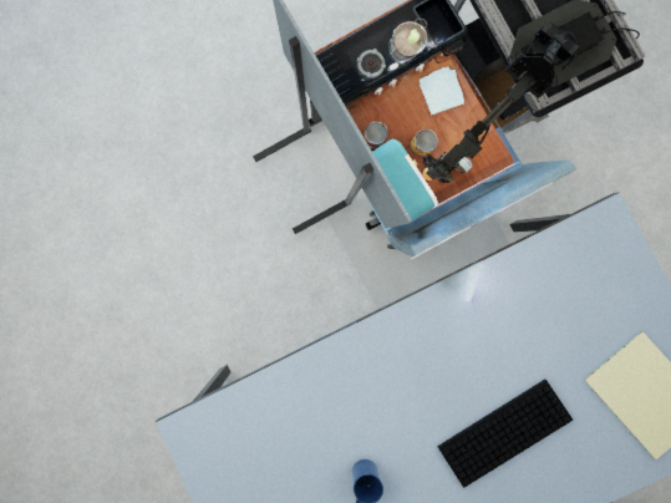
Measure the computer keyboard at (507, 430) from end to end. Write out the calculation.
True size ≈ 35.4 cm
Edges: (450, 467), (558, 399)
Size in pixels = √((558 − 450)² + (467 − 399)²) = 128 px
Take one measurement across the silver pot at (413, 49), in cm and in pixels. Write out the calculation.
True size ≈ 9.8 cm
Edges: (408, 21), (408, 56)
Size in pixels = 56 − 21 = 35 px
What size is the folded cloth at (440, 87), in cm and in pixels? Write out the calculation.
True size ≈ 12.0 cm
Edges: (435, 71), (448, 108)
Size in pixels = √((448 − 435)² + (108 − 71)²) = 39 px
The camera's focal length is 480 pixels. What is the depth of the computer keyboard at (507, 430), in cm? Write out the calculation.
Depth = focal length × true size / size in pixels = 480 × 35.4 / 128 = 132.8 cm
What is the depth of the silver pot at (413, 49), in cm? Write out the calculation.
Depth = focal length × true size / size in pixels = 480 × 9.8 / 35 = 134.4 cm
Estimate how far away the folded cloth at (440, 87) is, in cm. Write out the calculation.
Depth = focal length × true size / size in pixels = 480 × 12.0 / 39 = 147.7 cm
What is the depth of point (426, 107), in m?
1.446
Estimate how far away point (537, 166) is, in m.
1.457
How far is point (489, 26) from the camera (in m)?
1.429
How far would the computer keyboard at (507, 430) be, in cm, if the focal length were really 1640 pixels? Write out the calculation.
Depth = focal length × true size / size in pixels = 1640 × 35.4 / 128 = 453.6 cm
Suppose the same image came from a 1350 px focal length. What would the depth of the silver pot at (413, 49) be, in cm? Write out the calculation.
Depth = focal length × true size / size in pixels = 1350 × 9.8 / 35 = 378.0 cm
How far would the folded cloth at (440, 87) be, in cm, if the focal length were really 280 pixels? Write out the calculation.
Depth = focal length × true size / size in pixels = 280 × 12.0 / 39 = 86.2 cm
